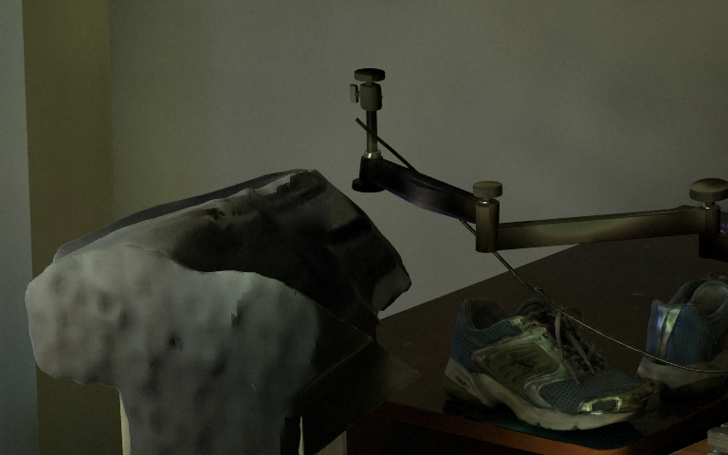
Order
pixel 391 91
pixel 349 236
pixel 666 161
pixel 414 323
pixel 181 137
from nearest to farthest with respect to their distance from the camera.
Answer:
pixel 349 236
pixel 414 323
pixel 666 161
pixel 391 91
pixel 181 137

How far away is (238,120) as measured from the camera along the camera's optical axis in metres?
4.427

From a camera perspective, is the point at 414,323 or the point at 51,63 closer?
the point at 414,323

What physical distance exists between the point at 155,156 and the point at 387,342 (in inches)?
51.65

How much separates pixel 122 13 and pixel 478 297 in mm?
1239

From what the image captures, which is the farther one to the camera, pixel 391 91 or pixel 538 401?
pixel 391 91

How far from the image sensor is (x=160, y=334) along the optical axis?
2.666 m

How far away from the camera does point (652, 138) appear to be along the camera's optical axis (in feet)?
13.004

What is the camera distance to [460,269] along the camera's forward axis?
4.219m

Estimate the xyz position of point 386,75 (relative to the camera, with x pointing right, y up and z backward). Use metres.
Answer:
(0.033, 0.224, -4.229)

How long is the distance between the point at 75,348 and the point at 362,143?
1639mm

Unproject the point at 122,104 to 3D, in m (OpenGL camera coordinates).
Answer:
(-0.384, 0.195, -4.571)

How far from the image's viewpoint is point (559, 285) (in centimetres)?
353.3

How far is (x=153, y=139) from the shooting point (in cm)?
454.6

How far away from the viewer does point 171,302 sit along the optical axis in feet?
8.724

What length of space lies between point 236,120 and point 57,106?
0.949 ft

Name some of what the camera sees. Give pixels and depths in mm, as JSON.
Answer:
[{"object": "grey shoe", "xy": [551, 382], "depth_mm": 3000}, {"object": "dark grey garment", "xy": [271, 260], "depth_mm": 2769}]

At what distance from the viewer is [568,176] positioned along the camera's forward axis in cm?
406.5
